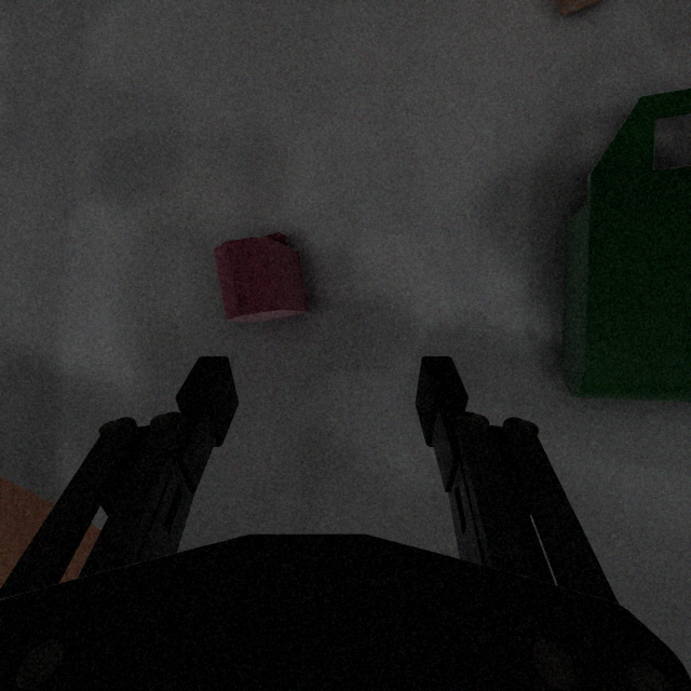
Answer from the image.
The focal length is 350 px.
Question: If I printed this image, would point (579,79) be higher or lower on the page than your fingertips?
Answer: Higher.

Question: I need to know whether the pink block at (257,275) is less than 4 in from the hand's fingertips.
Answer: Yep.

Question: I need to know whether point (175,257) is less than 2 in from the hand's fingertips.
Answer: Nope.

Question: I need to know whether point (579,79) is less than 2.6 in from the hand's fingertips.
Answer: Nope.

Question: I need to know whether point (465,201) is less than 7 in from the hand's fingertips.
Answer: Yep.

